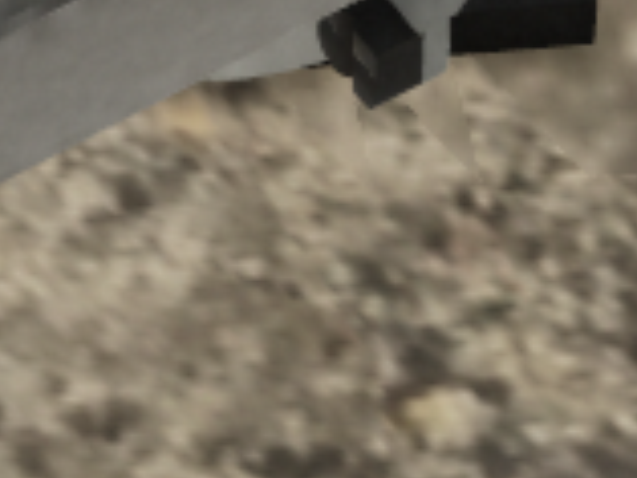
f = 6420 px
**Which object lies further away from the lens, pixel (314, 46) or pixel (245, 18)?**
I think pixel (314, 46).

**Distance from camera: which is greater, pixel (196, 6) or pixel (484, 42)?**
The more distant is pixel (484, 42).

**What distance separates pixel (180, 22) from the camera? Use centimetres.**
It's about 98.2 centimetres away.

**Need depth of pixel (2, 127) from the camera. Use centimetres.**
I'd say 97.4 centimetres.

